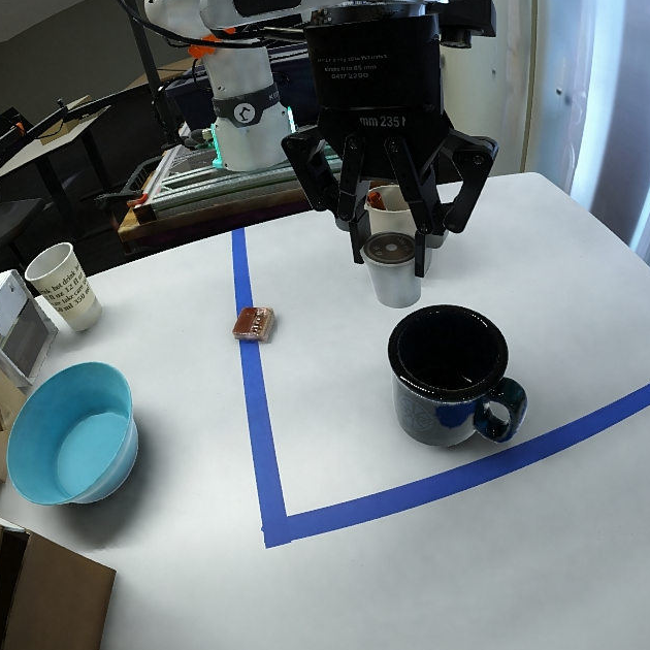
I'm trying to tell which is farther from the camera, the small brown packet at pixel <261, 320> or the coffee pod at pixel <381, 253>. The small brown packet.
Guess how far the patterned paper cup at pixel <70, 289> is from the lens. 49.9 centimeters.
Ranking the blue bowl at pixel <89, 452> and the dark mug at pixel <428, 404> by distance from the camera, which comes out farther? The blue bowl.
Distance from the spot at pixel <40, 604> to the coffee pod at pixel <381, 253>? 37.9 centimeters.
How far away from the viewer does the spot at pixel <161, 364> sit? 47.9 centimeters.
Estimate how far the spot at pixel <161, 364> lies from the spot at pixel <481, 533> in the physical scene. 41.1 centimeters.
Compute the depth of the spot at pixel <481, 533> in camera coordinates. 29.3 centimeters.
